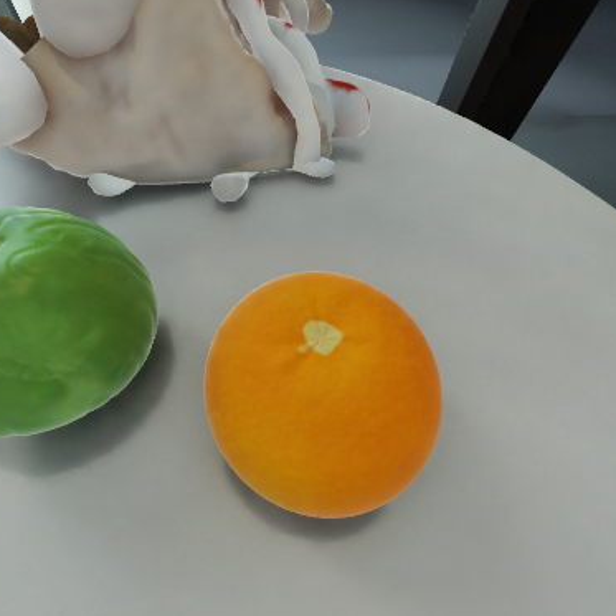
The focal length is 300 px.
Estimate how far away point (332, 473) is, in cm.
6.5
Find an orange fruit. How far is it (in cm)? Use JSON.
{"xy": [360, 416], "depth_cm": 6.5}
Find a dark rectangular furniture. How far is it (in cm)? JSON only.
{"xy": [512, 0], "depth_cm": 88.3}
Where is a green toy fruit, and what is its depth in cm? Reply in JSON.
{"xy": [65, 345], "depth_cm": 8.1}
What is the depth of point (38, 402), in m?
0.082
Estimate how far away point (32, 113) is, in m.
0.141
